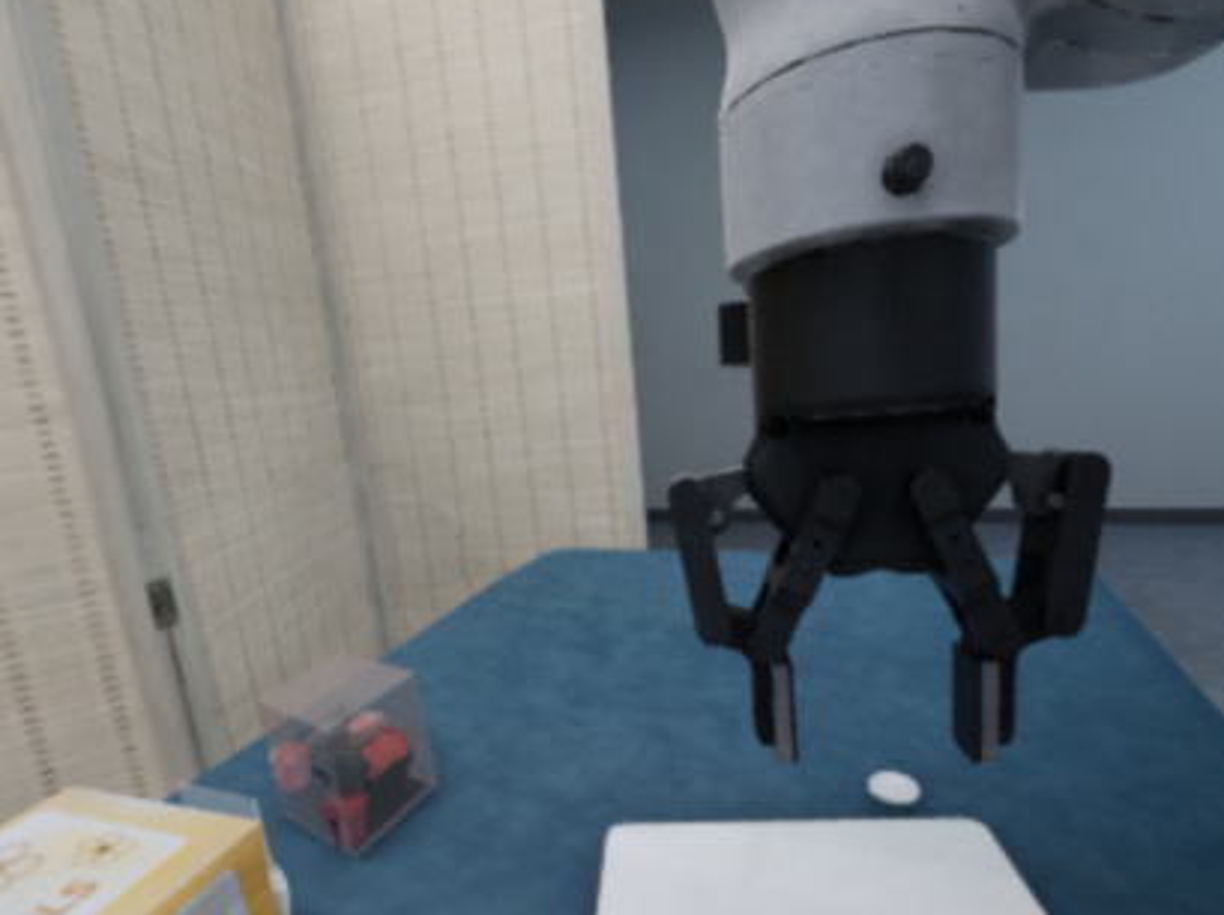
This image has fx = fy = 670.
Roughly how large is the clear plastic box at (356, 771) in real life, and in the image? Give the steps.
Real size ≈ 12.6 cm
Edges: (328, 658), (373, 839)
Size in pixels = sqrt((373 - 328)^2 + (839 - 658)^2) = 187 px
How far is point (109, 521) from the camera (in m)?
0.666
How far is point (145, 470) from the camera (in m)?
0.688
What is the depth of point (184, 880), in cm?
29.8
